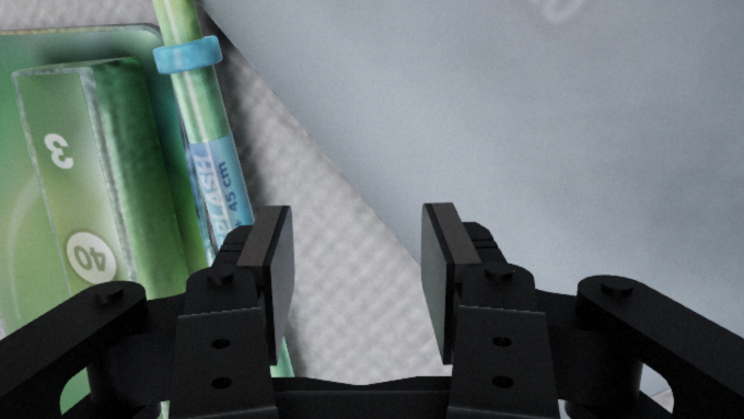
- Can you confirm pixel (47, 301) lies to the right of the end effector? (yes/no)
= no
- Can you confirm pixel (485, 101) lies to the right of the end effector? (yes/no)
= yes
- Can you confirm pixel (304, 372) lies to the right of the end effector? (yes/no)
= no
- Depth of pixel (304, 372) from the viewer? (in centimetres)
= 36.5
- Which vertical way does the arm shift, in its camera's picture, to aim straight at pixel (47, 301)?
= down
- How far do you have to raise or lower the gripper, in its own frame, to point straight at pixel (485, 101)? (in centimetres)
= 1.4 up
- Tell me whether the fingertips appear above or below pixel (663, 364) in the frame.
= above
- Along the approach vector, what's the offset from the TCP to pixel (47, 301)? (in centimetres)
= 23.4
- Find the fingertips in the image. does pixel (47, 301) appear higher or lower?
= lower
